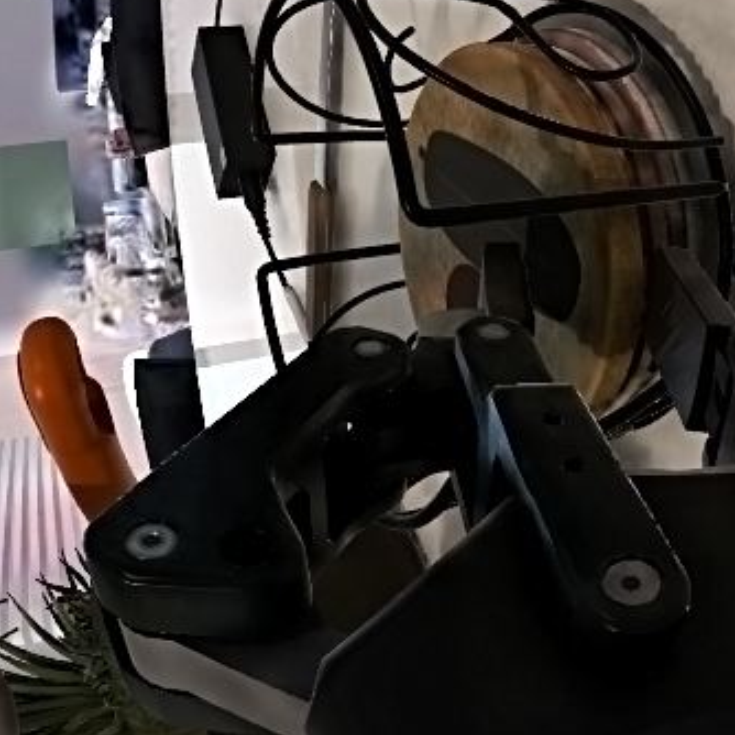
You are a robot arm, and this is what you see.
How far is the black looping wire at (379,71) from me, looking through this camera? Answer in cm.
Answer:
13.5 cm.
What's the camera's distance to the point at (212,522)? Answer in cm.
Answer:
8.6 cm.
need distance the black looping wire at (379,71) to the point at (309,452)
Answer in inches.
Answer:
2.7 in.
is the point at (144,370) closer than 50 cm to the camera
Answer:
No.
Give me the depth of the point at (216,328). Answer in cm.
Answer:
76.6 cm.
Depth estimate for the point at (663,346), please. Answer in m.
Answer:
0.153 m.
